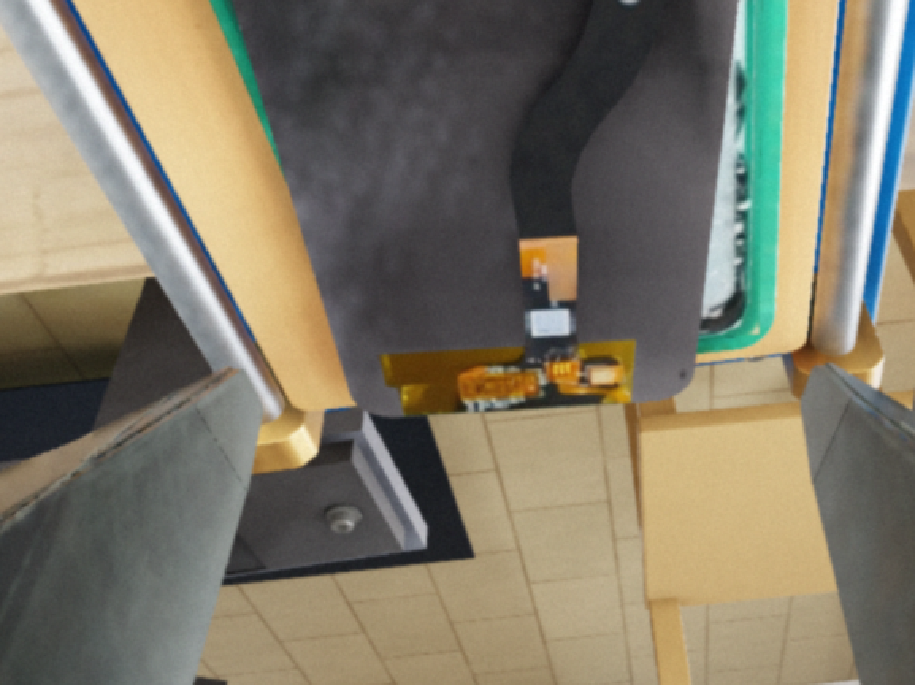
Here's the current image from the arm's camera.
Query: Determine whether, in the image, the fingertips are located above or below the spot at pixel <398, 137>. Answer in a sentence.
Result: In the image, the fingertips are below the spot at pixel <398, 137>.
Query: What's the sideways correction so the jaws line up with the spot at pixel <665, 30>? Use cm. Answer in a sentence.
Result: Centering the tool tip on the spot at pixel <665, 30> calls for a sideways translation of 2.1 centimeters to the right.
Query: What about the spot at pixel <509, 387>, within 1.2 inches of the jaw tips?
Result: No.
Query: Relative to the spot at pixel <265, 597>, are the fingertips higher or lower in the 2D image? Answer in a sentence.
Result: In the 2D image, the fingertips appear higher than the spot at pixel <265, 597>.
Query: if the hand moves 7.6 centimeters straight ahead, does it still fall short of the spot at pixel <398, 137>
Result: No.
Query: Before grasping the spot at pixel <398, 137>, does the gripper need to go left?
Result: Yes.
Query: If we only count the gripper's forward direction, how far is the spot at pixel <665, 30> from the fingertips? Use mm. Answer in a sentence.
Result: Depth-wise, along the approach, the spot at pixel <665, 30> lies in front of the fingers by 38 millimeters.
